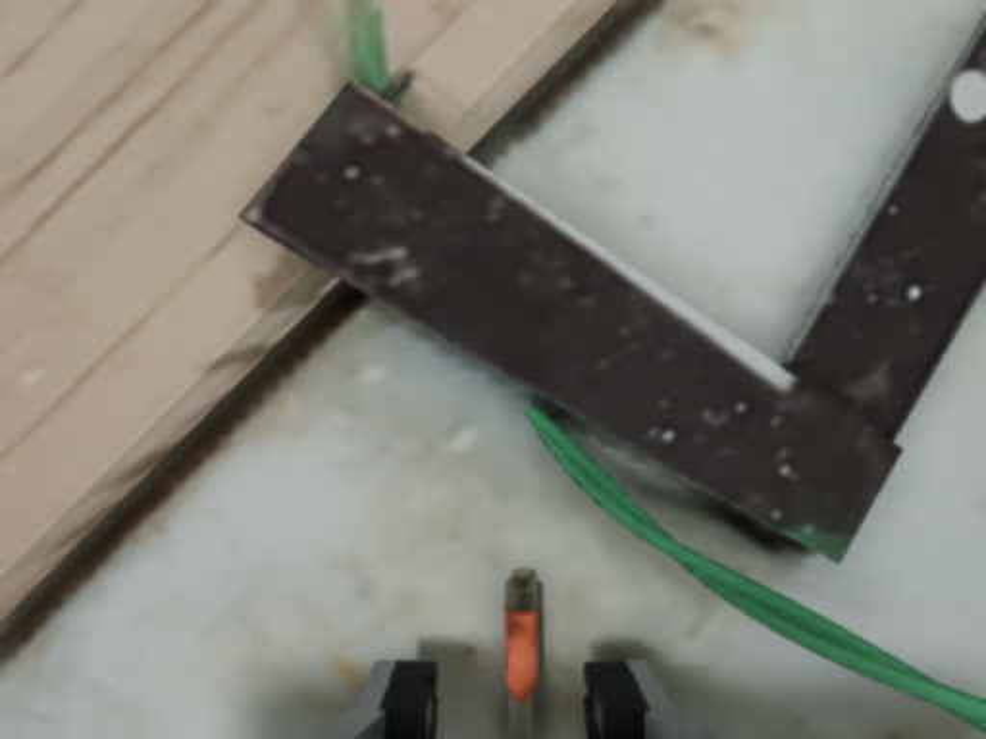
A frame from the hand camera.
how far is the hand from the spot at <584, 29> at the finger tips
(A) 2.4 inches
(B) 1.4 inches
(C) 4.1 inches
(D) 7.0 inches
(D) 7.0 inches

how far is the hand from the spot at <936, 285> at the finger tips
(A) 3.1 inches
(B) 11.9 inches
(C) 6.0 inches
(C) 6.0 inches

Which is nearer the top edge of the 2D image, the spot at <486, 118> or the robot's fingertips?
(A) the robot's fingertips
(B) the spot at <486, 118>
(B) the spot at <486, 118>

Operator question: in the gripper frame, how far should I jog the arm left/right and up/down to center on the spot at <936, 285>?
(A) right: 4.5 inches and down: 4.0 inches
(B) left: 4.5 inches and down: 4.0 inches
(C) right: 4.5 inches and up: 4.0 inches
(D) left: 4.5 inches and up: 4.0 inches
(C) right: 4.5 inches and up: 4.0 inches

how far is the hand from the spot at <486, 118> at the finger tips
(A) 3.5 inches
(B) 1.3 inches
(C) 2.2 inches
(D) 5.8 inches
(D) 5.8 inches

